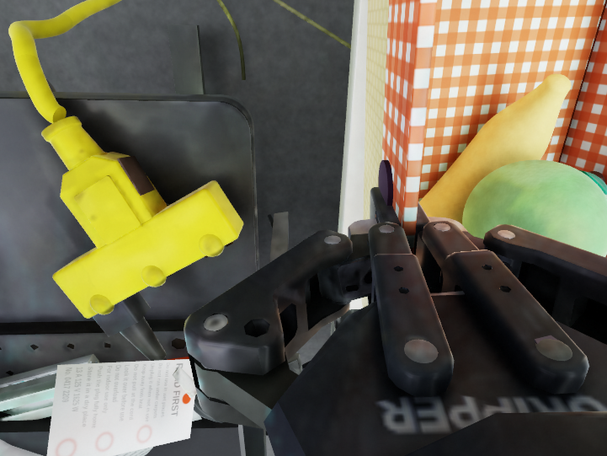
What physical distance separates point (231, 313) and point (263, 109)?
3.176 feet

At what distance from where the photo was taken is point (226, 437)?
0.28 meters

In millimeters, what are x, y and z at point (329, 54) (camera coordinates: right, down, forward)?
(63, -418, 942)

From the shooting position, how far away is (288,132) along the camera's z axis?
1033 mm

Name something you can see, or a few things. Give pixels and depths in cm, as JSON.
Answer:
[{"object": "yellow cord", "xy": [31, 79], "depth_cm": 19.9}, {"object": "yellow power outlet block", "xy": [140, 218], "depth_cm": 21.4}]

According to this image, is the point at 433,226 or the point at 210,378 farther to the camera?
the point at 433,226

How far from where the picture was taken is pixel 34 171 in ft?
0.76

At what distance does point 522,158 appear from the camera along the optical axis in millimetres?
202

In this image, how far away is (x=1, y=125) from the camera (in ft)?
0.72

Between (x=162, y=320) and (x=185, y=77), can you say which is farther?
(x=185, y=77)

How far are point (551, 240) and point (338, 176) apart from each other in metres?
0.99

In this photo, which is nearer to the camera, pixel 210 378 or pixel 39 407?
pixel 210 378

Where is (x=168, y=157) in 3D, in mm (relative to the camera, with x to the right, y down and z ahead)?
(-79, -42, 231)

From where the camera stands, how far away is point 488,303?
87 mm

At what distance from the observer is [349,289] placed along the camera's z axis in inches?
4.96

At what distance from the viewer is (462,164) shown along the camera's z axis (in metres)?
0.22

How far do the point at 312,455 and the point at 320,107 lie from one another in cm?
100.1

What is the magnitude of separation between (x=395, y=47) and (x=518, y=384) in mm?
109
